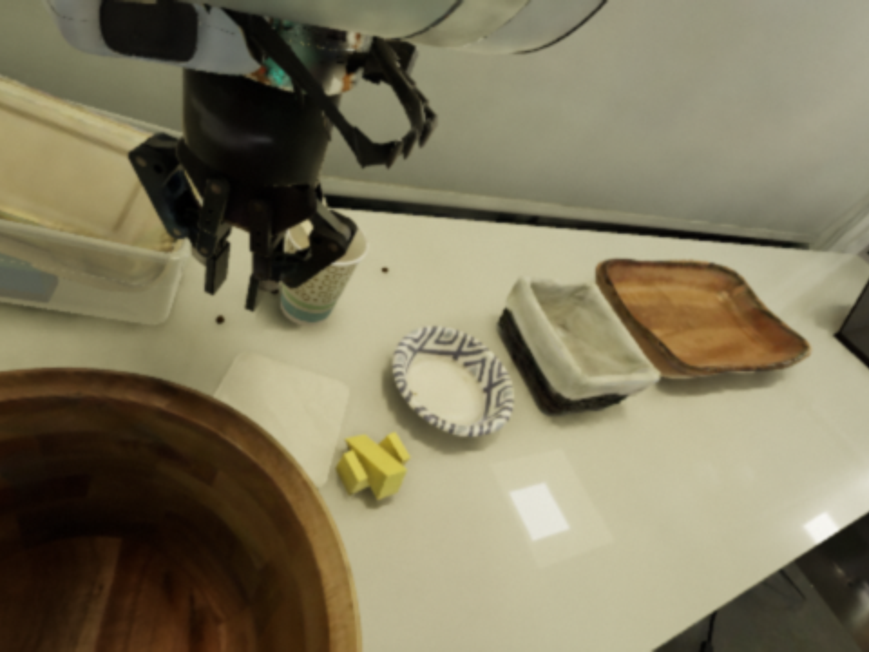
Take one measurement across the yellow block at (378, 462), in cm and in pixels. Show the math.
Actual size ~ 6.4 cm
Endpoints: (364, 435), (395, 492)
Size in the image = sqrt((395 - 364)**2 + (492 - 435)**2) = 65 px
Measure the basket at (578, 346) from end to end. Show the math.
Actual size ~ 21.4 cm
Endpoints: (517, 277), (610, 407)
Size in the image = sqrt((610 - 517)**2 + (407 - 277)**2) = 160 px
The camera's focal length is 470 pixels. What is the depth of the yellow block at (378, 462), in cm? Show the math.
Depth = focal length * actual size / size in the image = 470 * 6.4 / 65 = 46.3 cm
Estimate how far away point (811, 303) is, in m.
1.262
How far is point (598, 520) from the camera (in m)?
0.532
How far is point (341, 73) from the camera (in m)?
0.207
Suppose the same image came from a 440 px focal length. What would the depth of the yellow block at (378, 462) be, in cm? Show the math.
Depth = focal length * actual size / size in the image = 440 * 6.4 / 65 = 43.3 cm
